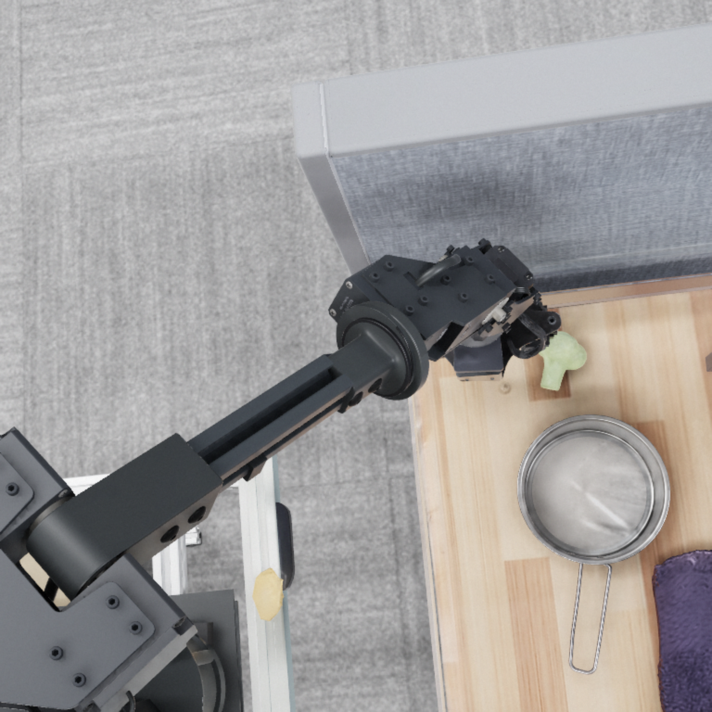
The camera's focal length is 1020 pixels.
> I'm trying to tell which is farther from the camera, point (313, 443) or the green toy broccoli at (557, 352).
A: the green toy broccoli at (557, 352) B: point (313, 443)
B: point (313, 443)
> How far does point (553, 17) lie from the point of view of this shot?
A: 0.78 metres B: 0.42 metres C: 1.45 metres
C: 1.45 metres
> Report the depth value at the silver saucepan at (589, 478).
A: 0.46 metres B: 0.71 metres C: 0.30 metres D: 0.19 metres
B: 0.71 metres
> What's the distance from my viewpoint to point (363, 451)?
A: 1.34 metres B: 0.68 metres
A: 1.34 metres
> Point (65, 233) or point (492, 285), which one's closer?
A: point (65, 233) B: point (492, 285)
B: point (492, 285)
